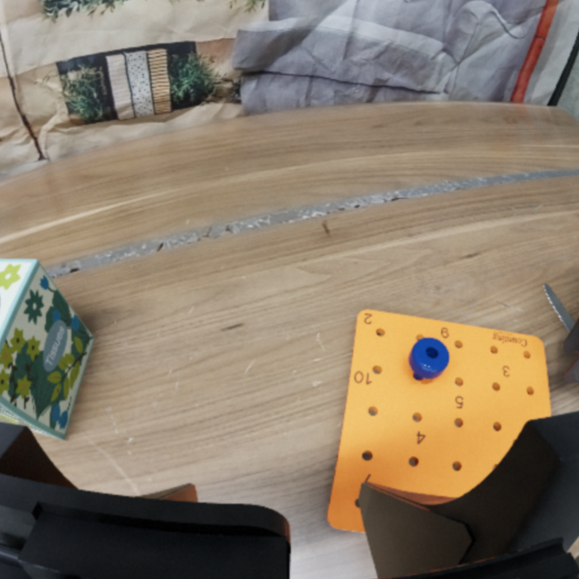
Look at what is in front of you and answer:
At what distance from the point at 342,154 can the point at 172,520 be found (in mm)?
571

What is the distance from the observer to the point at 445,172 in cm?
53.6

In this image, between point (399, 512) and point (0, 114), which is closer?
point (399, 512)

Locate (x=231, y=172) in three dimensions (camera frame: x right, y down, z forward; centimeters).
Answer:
(-7.9, -16.2, 52.4)

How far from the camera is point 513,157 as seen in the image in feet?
1.90

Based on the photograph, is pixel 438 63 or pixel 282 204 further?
pixel 438 63

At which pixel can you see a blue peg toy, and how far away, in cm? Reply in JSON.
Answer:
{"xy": [427, 355], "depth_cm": 31.8}

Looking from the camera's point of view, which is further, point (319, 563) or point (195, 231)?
point (195, 231)

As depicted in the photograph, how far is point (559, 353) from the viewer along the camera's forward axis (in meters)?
0.36

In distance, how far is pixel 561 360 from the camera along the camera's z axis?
0.35m

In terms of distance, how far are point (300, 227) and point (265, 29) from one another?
31.5cm

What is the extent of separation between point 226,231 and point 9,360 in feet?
0.94

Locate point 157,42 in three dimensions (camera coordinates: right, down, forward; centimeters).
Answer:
(-18.3, -35.4, 46.1)

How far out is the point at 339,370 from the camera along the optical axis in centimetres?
35.1

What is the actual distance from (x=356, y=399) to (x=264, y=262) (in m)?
0.18

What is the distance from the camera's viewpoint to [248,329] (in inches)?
14.80

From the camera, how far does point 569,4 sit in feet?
1.73

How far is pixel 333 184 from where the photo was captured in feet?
1.67
